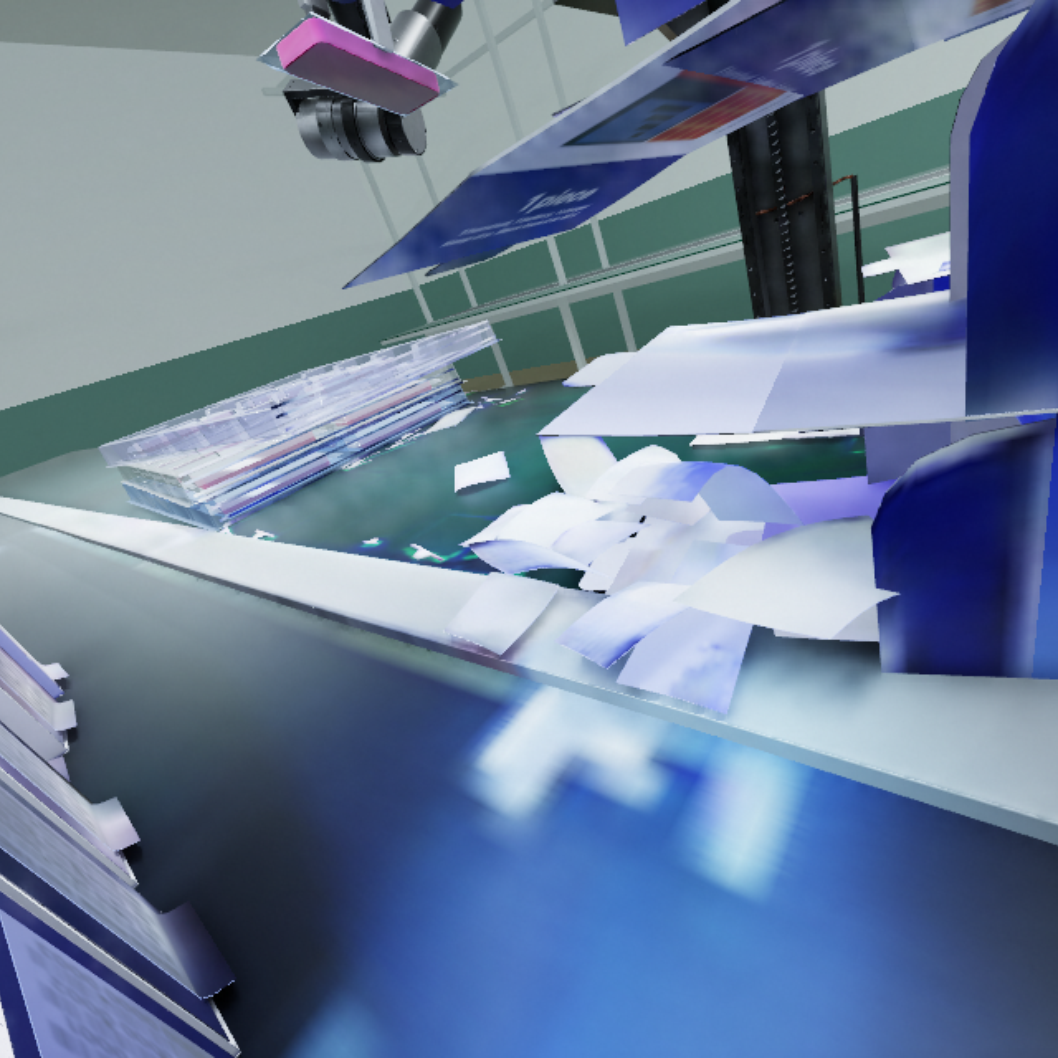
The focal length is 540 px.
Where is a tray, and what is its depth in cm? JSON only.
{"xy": [344, 386], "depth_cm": 52.1}
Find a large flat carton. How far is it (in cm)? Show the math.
Location: (633, 147)
Endpoints: (356, 285), (718, 76)
Span in pixels = sqrt((718 - 356)^2 + (285 - 76)^2) = 418 px
Actual span: about 10.7 cm
Depth = focal length * actual span / span in pixels = 540 * 10.7 / 418 = 13.8 cm
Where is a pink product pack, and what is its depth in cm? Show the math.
Location: (381, 83)
Endpoints: (282, 36), (428, 102)
Span in pixels = sqrt((428 - 282)^2 + (102 - 36)^2) = 160 px
Actual span: about 11.6 cm
Depth = focal length * actual span / span in pixels = 540 * 11.6 / 160 = 39.1 cm
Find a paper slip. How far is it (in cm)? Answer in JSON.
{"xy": [599, 629], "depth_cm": 17.6}
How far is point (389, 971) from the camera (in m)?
0.124
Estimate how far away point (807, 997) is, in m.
0.100
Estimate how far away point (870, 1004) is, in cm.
9.7
